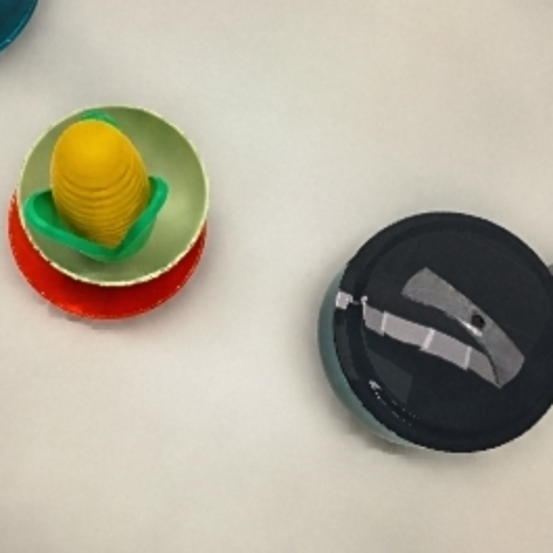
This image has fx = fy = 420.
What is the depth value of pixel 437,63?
about 28.8 cm
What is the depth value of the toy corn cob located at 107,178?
about 14.2 cm
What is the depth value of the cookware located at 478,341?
about 19.4 cm
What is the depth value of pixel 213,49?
about 26.1 cm
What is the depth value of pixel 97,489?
about 17.9 cm
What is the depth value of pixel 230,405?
about 20.5 cm
